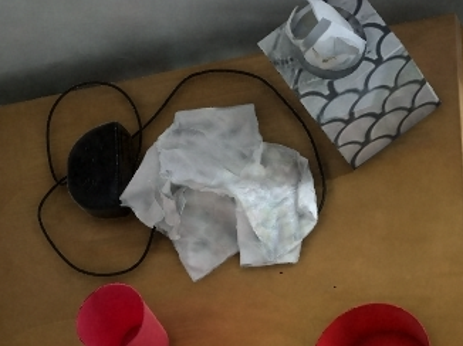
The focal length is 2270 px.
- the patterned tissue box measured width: 0.4 ft
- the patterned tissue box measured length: 0.5 ft
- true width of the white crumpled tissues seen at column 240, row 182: 0.6 ft
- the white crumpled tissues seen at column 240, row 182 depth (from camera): 7.6 ft
